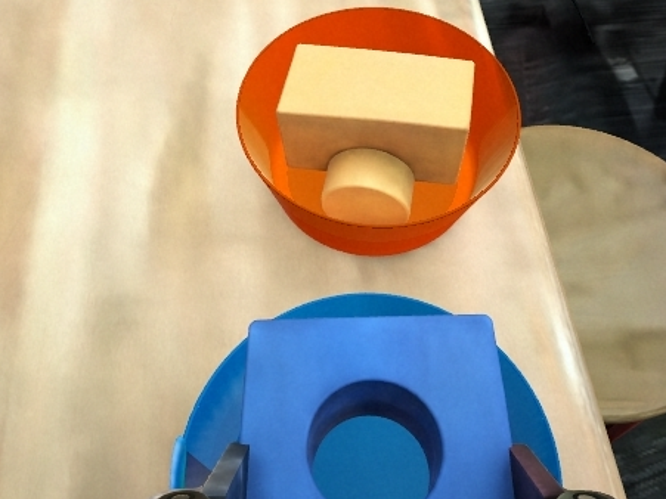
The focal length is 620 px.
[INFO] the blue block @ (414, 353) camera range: 18 centimeters
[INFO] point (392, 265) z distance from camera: 28 centimeters
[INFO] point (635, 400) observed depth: 55 centimeters
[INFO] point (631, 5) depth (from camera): 177 centimeters
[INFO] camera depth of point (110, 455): 24 centimeters
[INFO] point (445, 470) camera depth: 17 centimeters
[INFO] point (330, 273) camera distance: 28 centimeters
